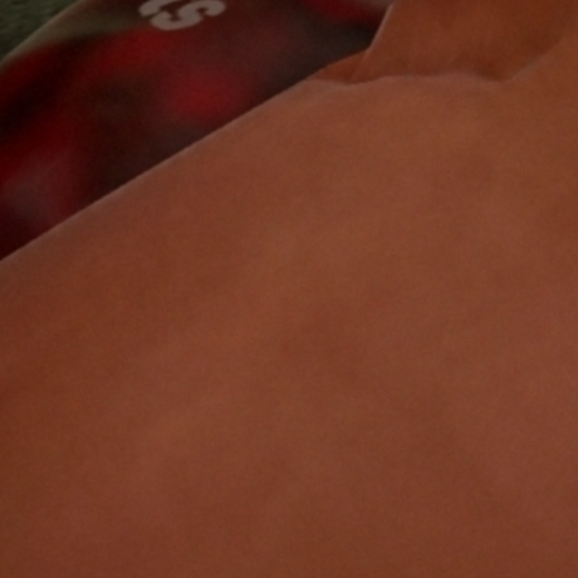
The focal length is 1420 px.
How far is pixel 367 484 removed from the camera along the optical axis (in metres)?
0.12

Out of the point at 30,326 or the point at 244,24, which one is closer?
the point at 30,326

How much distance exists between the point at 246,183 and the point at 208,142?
1.9cm

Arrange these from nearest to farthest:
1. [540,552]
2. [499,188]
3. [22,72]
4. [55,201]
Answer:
[540,552] < [499,188] < [55,201] < [22,72]

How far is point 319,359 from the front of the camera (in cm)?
12.4

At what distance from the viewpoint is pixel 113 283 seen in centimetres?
14.4

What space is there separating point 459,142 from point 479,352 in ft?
0.10

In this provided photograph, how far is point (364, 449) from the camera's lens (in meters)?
0.12

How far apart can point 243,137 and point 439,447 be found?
0.06m

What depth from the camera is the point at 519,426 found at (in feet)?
0.38

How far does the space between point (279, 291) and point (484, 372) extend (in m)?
0.02

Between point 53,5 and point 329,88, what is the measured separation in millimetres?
196

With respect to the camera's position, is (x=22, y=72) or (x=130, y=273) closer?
(x=130, y=273)

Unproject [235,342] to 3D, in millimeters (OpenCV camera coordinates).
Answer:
(-5, 5, 129)

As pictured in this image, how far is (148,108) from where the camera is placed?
24.1 cm

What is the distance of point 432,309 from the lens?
0.413ft

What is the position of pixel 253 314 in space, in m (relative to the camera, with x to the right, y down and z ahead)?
(-0.003, 0.002, 0.131)

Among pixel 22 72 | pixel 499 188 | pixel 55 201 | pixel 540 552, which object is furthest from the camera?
pixel 22 72

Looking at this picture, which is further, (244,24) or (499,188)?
(244,24)

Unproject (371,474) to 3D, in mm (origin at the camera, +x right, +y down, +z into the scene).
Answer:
(7, 15, 116)

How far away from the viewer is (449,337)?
12.3 cm

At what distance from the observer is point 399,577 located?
10.9 cm

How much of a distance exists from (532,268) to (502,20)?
47 mm
